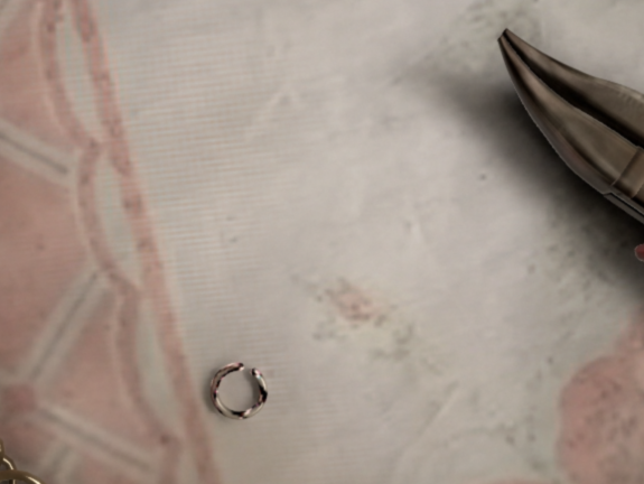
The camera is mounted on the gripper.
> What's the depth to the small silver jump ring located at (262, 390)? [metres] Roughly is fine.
0.11 metres
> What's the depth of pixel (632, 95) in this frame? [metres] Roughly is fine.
0.10 metres
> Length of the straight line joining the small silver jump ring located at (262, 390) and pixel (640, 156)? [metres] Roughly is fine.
0.07 metres
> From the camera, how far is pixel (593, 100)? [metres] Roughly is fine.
0.10 metres
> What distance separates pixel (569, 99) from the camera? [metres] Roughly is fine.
0.10 metres
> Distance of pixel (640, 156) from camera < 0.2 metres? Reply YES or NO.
YES
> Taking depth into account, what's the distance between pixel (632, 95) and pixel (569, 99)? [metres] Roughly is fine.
0.01 metres
